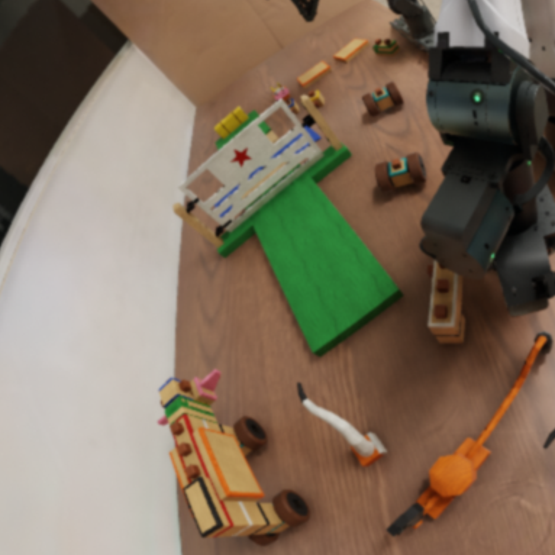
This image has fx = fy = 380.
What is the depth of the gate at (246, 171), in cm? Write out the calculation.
True size ≈ 25.2 cm
Edges: (202, 208), (305, 124)
Size in the image = √((305 - 202)² + (208 - 124)²) = 133 px
Distance = focal length · true size / size in the image = 380 · 25.2 / 133 = 72.0 cm
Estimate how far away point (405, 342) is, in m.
0.472
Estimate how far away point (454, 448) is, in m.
0.358
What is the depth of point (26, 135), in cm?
63.4
